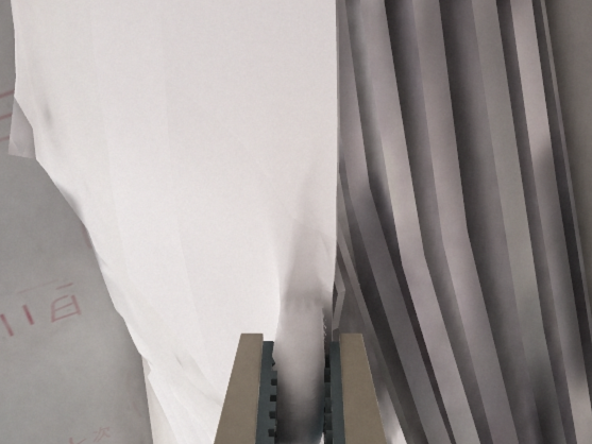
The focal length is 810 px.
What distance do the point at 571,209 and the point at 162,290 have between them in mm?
157

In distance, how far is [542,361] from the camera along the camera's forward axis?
18.4cm

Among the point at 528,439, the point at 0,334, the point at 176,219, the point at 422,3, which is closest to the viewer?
the point at 422,3

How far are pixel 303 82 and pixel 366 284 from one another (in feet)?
0.173

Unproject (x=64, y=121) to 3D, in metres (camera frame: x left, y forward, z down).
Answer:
(0.095, 0.333, -0.041)

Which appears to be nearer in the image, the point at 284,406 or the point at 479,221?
the point at 284,406

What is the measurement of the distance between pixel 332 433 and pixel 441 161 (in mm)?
67

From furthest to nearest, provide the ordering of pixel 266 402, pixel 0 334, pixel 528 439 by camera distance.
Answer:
pixel 0 334, pixel 528 439, pixel 266 402

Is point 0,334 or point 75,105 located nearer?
point 75,105

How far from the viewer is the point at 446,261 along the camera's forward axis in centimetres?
17.8

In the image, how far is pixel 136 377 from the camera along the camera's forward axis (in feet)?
2.799

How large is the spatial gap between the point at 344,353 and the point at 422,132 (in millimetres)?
52

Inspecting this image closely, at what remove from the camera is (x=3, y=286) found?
653 mm

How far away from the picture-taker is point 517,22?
0.166 metres

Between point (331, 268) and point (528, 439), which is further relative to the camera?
point (528, 439)

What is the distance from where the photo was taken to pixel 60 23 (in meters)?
0.305

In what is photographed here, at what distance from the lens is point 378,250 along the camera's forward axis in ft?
0.567

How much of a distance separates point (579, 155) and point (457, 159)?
2.8 cm

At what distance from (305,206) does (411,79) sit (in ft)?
0.135

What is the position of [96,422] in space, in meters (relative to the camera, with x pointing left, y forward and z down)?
(0.217, 0.875, 0.217)

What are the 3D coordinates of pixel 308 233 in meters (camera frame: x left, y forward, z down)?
(-0.002, 0.148, 0.002)

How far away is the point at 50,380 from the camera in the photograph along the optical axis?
0.778 metres

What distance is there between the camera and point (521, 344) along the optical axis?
18.2 centimetres
